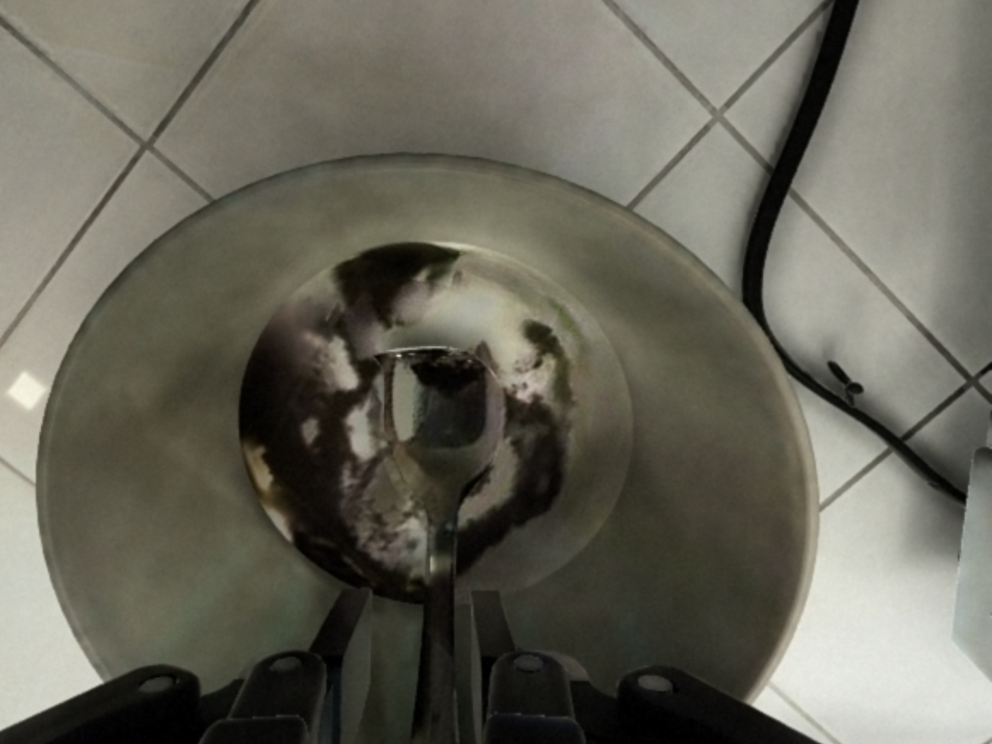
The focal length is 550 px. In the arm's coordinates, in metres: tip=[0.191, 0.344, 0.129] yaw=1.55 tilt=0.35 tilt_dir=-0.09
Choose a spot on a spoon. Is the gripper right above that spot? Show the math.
Spoon: pixel (427, 446)
Where the gripper would land: (430, 528)
Gap right in the image ≈ 0.001 m
Gap up in the image ≈ 0.037 m
Image right, in the arm's axes = (cos(yaw), sin(yaw)) = (cos(1.55), sin(1.55)) = (0.021, 1.000)
Image up, in the arm's axes = (-sin(yaw), cos(yaw)) = (-1.000, 0.021)
Move = gap right * image right + gap up * image up = 0.001 * (0.021, 1.000) + 0.037 * (-1.000, 0.021) = (-0.037, 0.002) m
Target = tip + move = (0.191, 0.344) + (-0.037, 0.002) = (0.154, 0.346) m
Length of the move = sqrt((-0.037)^2 + 0.002^2) = 0.037 m
Lined up (within 0.02 m)? 0.037 >= 0.02, so no
